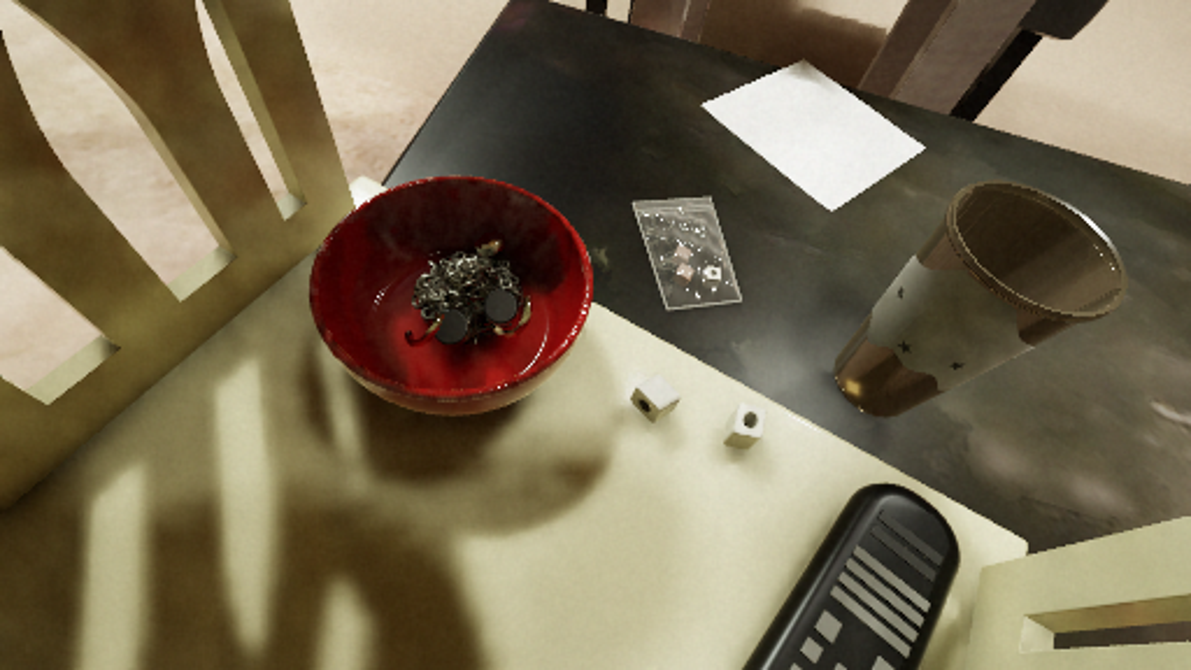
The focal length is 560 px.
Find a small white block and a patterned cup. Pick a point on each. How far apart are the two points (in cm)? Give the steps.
Small white block: at (747, 436), depth ≈ 26.7 cm
Patterned cup: at (978, 291), depth ≈ 28.4 cm
Offset across the image ≈ 13.9 cm
Depth offset = 28.4 − 26.7 = 1.7 cm
Total distance = √(offset across the image² + depth offset²) = √(13.9² + 1.7²) = 14.0 cm
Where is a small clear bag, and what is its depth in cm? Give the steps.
Location: (687, 222)
Edges: (651, 263), (723, 241)
Apparent span = √((723 − 651)² + (263 − 241)²) = 75 px
Real span ≈ 6.4 cm
Depth = focal length × real span ÷ apparent span = 560 × 6.4 ÷ 75 = 47.8 cm
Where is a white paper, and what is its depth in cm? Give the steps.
Location: (794, 103)
Edges: (755, 81), (879, 180)
Apparent span = √((879 − 755)² + (180 − 81)²) = 159 px
Real span ≈ 16.9 cm
Depth = focal length × real span ÷ apparent span = 560 × 16.9 ÷ 159 = 59.5 cm
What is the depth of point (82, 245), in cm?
20.2
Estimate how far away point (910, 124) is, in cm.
60.5
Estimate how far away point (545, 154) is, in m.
0.507
